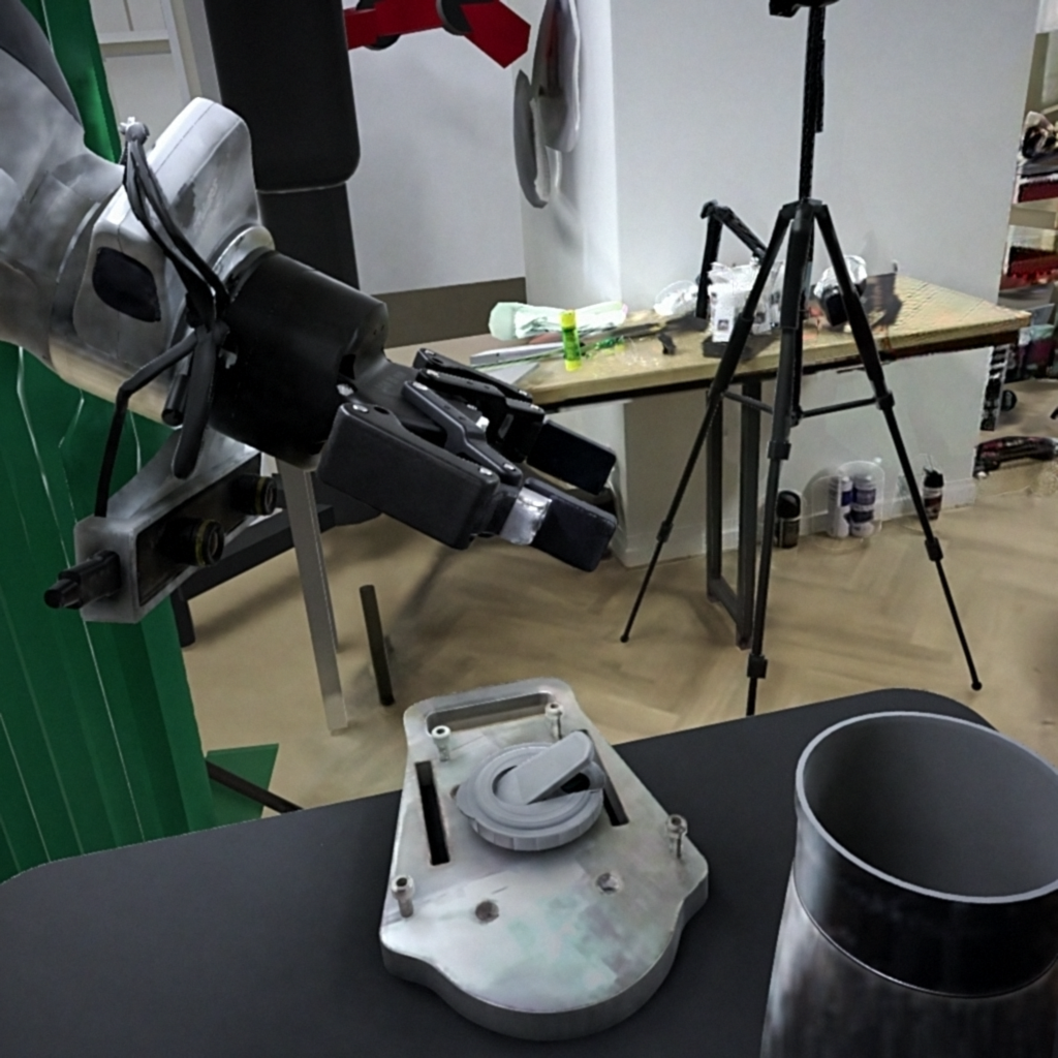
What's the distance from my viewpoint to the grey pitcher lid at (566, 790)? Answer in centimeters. 58.1 cm
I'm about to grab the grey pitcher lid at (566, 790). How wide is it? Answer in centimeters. 9.2 cm
